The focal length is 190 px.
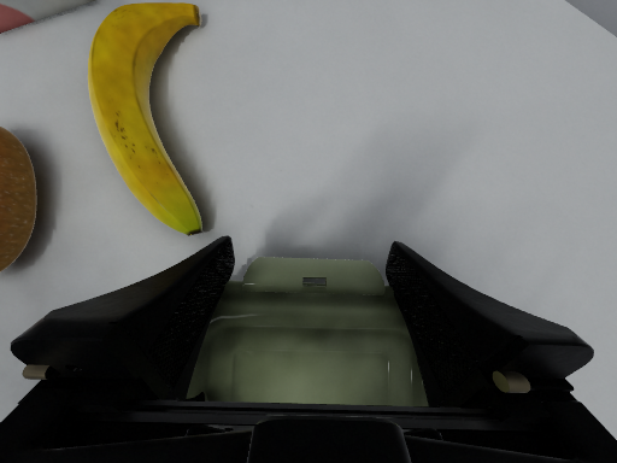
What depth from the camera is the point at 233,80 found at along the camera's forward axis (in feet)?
0.569

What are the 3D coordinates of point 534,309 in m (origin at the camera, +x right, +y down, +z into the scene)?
(0.187, 0.064, 0.160)

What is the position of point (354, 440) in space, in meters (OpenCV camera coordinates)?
(0.006, 0.025, 0.023)

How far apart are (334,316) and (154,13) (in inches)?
10.31

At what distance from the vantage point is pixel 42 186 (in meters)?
0.161

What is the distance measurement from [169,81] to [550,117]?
0.345 m

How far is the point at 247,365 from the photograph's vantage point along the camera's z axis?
0.106m

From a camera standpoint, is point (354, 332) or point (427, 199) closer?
point (354, 332)

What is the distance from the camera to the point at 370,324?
10.2cm

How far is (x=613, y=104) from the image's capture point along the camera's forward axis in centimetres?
17.9

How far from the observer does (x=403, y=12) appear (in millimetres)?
184

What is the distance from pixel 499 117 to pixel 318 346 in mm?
246

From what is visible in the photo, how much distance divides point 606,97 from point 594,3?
0.101 m

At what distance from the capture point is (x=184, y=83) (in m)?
0.172

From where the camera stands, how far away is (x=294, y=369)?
0.348ft

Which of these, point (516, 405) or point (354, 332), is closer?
point (516, 405)

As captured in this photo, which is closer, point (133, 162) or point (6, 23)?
point (133, 162)
